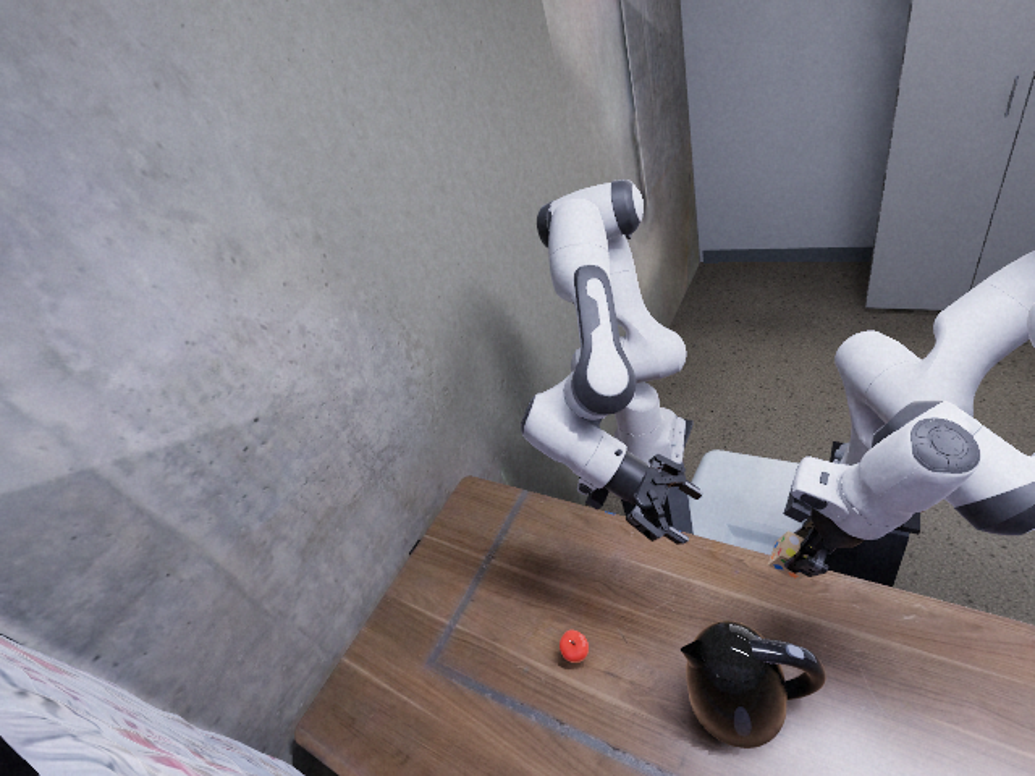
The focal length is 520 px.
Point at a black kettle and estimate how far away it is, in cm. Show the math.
Pixel: (757, 697)
Opposite edges: (698, 633), (785, 715)
Apparent span = sqrt((785 - 698)**2 + (715 - 633)**2) = 120 px
Real span ~ 19.5 cm
Depth = focal length * real span / apparent span = 520 * 19.5 / 120 = 84.5 cm
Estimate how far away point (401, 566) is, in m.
1.39
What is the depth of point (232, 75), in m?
0.88
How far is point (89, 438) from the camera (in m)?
0.77
